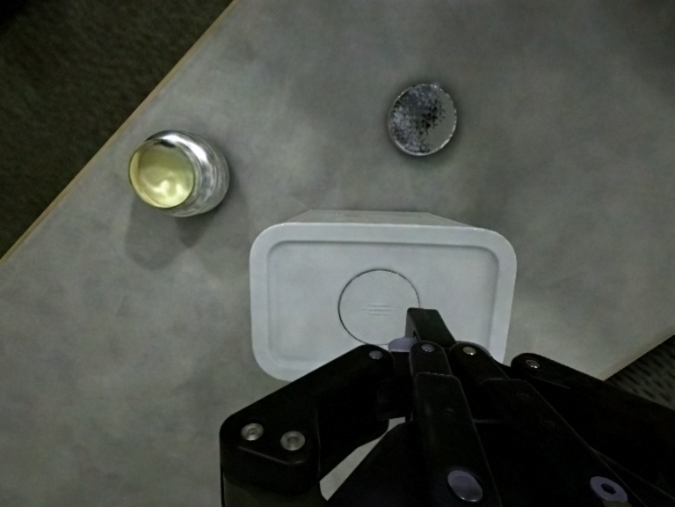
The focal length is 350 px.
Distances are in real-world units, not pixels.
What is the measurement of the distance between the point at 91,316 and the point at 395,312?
14.57 inches

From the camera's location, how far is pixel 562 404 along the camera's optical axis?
0.364 ft

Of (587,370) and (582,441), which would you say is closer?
(582,441)

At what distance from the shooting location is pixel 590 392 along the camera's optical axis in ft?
0.325

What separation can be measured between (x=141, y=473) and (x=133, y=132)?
416 millimetres

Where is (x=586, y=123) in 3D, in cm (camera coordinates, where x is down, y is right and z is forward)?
(-12.5, 23.9, 34.0)

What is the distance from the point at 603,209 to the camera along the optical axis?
35.7 centimetres

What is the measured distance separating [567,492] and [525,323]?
0.365 metres

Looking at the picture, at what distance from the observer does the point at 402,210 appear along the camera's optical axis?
36.6 cm

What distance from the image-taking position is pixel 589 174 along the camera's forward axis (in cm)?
35.0

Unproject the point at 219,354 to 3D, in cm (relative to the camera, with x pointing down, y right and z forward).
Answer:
(11.7, -13.7, 41.1)

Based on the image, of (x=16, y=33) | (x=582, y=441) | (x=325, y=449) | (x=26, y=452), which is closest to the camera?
(x=582, y=441)

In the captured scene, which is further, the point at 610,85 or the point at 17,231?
the point at 17,231

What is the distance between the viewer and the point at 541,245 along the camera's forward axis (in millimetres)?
368

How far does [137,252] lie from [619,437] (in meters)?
0.417

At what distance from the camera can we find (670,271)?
0.369m

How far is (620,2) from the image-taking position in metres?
0.317

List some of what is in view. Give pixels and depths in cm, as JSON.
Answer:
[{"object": "candle jar", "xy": [167, 167], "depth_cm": 31.9}, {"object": "round silver lid", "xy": [413, 118], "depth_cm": 33.3}]
